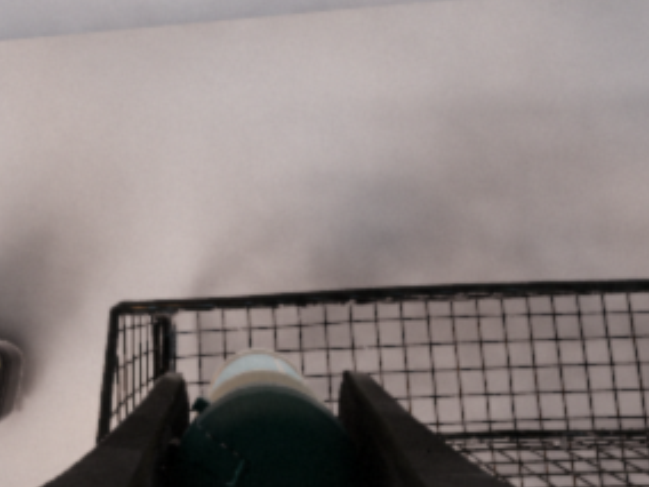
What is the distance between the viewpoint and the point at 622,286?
189mm

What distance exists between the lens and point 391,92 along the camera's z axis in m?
0.319

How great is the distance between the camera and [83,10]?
26.7 centimetres

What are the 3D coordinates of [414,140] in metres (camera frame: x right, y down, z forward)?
(0.048, -0.065, 0.317)

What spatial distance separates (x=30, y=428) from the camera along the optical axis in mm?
251

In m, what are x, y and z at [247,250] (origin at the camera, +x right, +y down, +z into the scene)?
(-0.053, 0.004, 0.288)

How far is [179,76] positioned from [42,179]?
109mm

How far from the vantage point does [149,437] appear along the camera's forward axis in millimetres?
81

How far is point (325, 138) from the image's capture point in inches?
12.07

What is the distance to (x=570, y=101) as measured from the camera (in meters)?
0.338

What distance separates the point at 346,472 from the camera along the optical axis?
0.091 m

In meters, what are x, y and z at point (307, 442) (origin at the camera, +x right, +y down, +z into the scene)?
(-0.005, 0.037, 0.090)

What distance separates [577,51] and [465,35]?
7.1cm

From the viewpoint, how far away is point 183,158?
0.289m

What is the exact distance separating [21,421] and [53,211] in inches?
4.94
